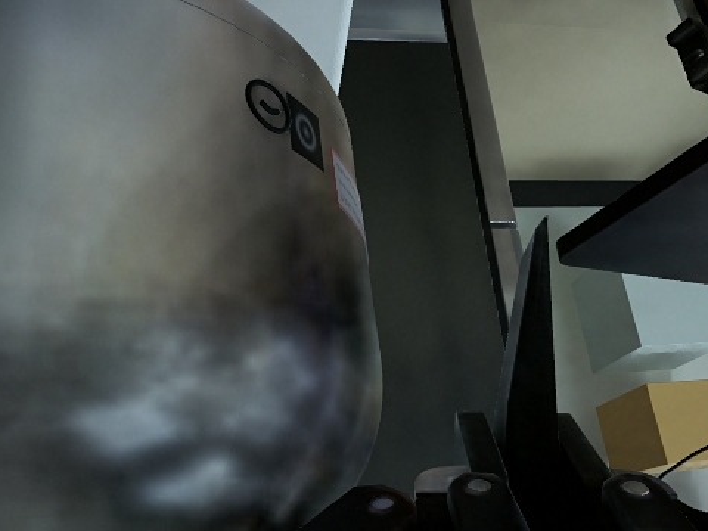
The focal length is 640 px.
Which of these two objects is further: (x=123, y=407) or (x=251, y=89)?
(x=251, y=89)

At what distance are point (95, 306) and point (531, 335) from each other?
0.328ft

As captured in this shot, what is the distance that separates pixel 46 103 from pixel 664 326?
167.0cm

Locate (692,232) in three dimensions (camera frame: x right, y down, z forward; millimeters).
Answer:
(288, -28, 531)

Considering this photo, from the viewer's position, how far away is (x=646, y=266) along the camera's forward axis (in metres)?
0.590

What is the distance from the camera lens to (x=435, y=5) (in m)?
1.129

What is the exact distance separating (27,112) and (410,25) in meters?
1.079

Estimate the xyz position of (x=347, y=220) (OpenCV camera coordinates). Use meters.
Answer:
(-0.001, -0.011, 0.153)

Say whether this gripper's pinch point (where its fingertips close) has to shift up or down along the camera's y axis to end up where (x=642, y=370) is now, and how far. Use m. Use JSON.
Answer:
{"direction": "down", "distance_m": 0.251}

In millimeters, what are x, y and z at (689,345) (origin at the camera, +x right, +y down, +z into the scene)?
(838, 201, 1559)

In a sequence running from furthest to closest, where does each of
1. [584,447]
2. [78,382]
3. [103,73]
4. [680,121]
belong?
[680,121] > [584,447] > [103,73] > [78,382]

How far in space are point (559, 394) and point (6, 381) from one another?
71.90 inches

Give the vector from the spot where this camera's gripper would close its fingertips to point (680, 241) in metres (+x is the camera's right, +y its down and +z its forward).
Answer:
(0.244, -0.069, 0.380)

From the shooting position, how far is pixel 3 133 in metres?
0.103

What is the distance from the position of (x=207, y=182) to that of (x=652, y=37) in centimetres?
164.9

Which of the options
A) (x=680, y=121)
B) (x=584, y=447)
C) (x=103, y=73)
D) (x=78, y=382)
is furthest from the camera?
(x=680, y=121)

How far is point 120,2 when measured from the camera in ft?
0.400

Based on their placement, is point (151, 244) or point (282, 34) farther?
point (282, 34)

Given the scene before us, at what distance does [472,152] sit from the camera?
1004 millimetres

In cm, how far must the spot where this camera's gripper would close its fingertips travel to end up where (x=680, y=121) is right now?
194.8

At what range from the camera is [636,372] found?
182.9 cm

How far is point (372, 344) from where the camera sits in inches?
5.85

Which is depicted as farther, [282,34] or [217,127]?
[282,34]

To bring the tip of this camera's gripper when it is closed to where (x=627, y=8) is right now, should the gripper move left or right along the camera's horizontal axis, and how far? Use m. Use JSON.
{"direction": "right", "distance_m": 0.570}

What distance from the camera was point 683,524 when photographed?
106mm

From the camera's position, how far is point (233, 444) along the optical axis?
4.23 inches
